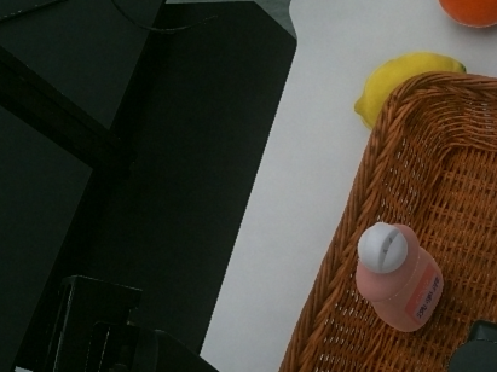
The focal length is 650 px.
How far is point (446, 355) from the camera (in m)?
0.445
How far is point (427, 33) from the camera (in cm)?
57.5
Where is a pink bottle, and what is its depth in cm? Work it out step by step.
Pixel: (422, 289)
Edge pixels: (374, 307), (429, 253)
Apparent size = √((429 − 374)² + (307 − 253)²) = 77 px
Physical size ≈ 4.9 cm
Distance from the camera = focal length × physical size / apparent size = 650 × 4.9 / 77 = 41.4 cm
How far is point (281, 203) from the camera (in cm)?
56.6
